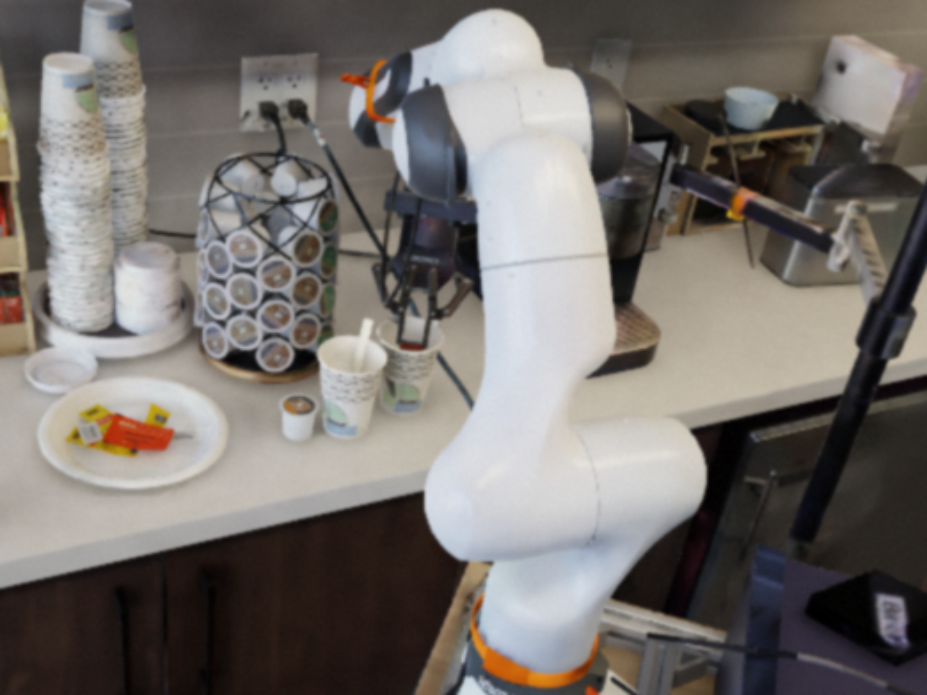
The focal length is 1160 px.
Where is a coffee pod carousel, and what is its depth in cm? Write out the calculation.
Position in the image: (318, 194)
Opposite edges: (197, 266), (337, 269)
Apparent size = √((337 − 197)² + (269 − 266)²) = 140 px
Physical size ≈ 18.7 cm
Depth = focal length × physical size ÷ apparent size = 1160 × 18.7 ÷ 140 = 154.9 cm
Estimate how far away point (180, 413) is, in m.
1.521
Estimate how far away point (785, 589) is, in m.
1.223
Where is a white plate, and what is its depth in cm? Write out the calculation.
Position in the image: (171, 399)
Opposite edges: (37, 432), (227, 432)
Apparent size = 227 − 37 = 190 px
Physical size ≈ 22.8 cm
Depth = focal length × physical size ÷ apparent size = 1160 × 22.8 ÷ 190 = 139.2 cm
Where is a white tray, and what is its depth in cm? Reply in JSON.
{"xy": [142, 345], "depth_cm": 159.7}
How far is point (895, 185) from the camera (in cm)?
199.3
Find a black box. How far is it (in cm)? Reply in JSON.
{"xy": [895, 639], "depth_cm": 113.8}
